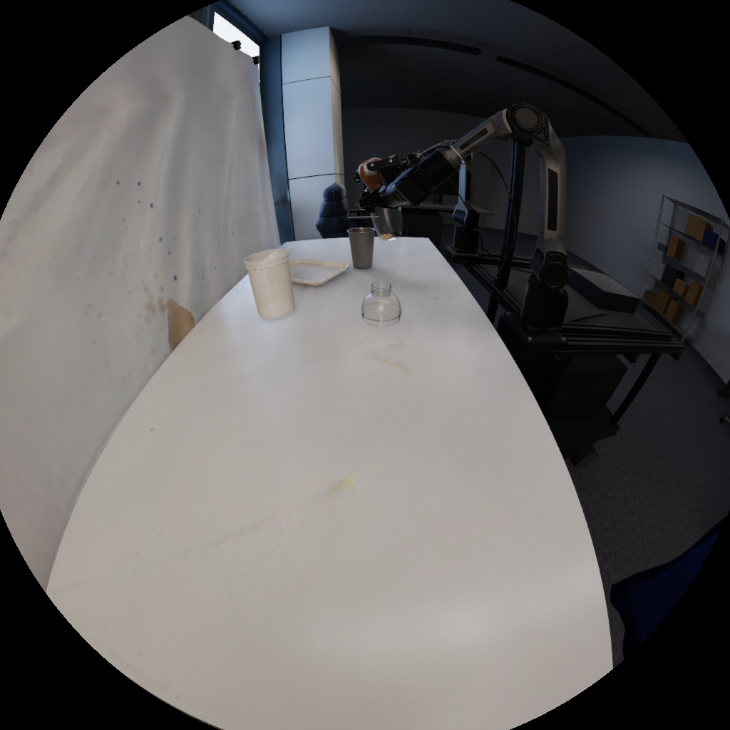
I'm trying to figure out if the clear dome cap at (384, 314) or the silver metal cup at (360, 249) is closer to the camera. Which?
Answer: The clear dome cap is nearer.
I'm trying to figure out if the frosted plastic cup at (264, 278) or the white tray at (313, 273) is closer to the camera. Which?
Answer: The frosted plastic cup is nearer.
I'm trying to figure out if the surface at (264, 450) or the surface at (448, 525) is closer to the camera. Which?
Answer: The surface at (448, 525) is nearer.
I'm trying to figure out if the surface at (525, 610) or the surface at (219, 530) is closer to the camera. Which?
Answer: The surface at (525, 610) is nearer.
